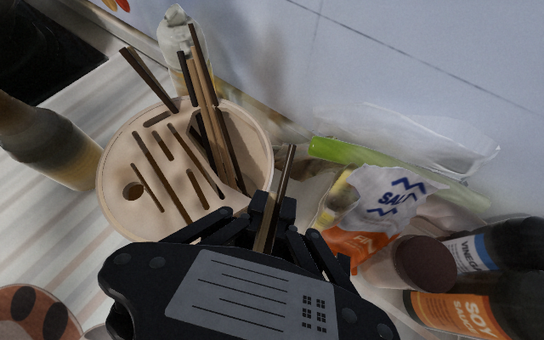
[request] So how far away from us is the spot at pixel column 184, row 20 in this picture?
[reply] Roughly 319 mm from the viewpoint.
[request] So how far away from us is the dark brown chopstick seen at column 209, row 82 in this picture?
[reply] Roughly 223 mm from the viewpoint.
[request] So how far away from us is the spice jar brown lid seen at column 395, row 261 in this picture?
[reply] Roughly 263 mm from the viewpoint.
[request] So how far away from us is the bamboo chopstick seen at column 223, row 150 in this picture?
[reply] Roughly 263 mm from the viewpoint.
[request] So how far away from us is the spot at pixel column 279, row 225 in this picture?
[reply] Roughly 111 mm from the viewpoint.
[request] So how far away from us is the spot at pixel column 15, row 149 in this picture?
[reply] Roughly 285 mm from the viewpoint.
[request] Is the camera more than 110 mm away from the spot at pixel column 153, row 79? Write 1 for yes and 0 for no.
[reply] 1
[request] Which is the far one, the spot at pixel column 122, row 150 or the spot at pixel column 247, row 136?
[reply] My answer is the spot at pixel column 247, row 136.
